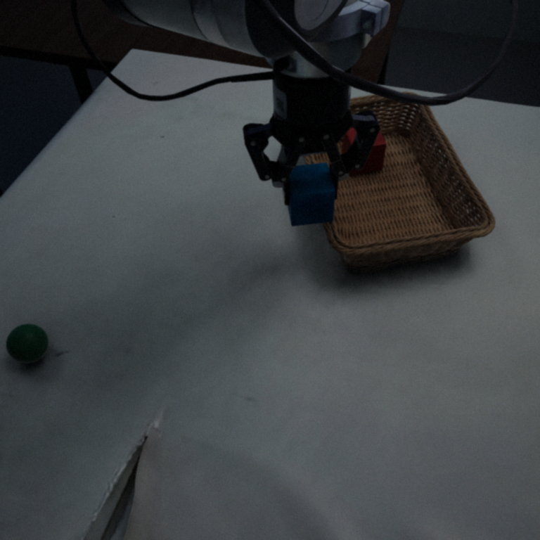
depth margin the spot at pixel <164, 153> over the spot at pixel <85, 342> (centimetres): 22
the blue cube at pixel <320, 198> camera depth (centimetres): 61
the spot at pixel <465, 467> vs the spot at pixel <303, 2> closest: spot at pixel <303, 2>
